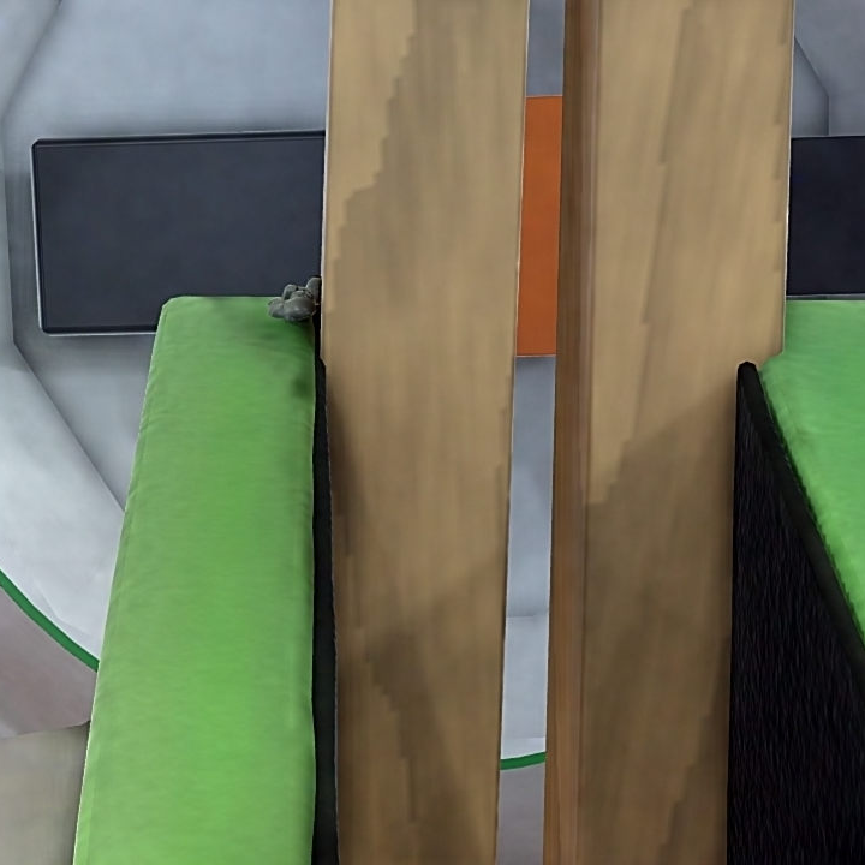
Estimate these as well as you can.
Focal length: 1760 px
Query: To grab the surface at (85, 656), do I steer left or right?
Result: Left
Query: how much further forward from the gripper tips to the surface at (85, 656)
Answer in metres.
Result: About 0.060 m
